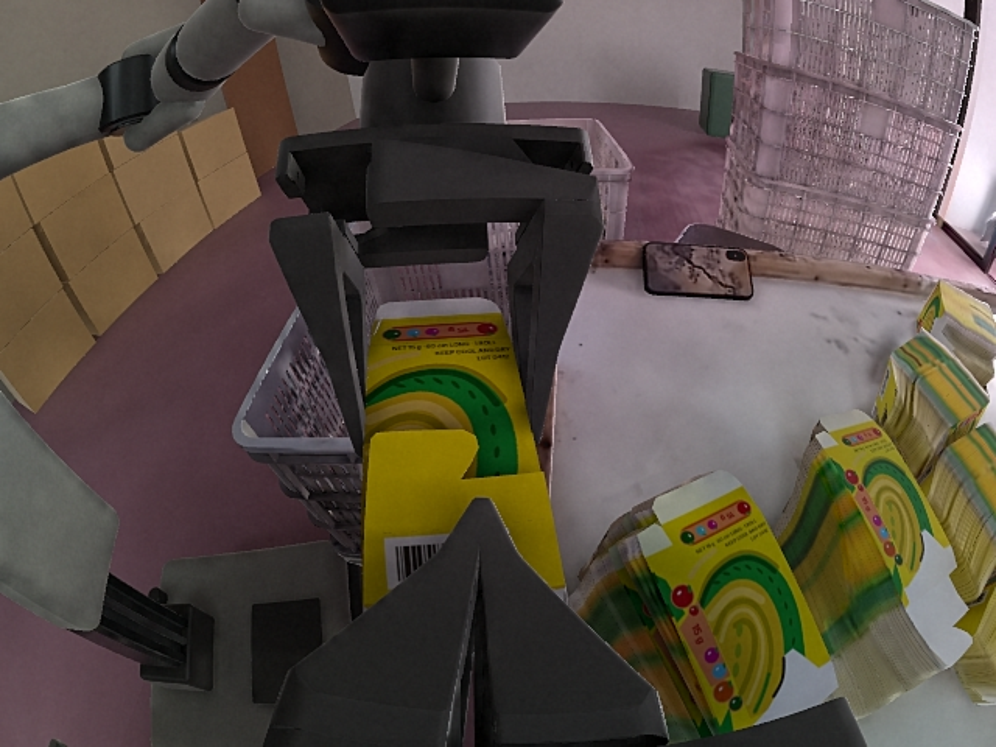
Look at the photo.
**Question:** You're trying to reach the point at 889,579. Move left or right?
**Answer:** right

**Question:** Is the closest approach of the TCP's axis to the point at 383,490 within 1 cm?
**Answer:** no

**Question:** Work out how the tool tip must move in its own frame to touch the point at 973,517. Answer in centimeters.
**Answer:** The gripper should go 36.6 cm to the right, 9.5 cm down and 3.8 cm forward.

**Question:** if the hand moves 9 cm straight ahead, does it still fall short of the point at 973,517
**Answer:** no

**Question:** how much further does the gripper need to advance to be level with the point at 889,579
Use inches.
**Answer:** Roughly 0.4 in.

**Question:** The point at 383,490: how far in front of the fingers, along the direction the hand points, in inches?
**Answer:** Estimated 0.3 in.

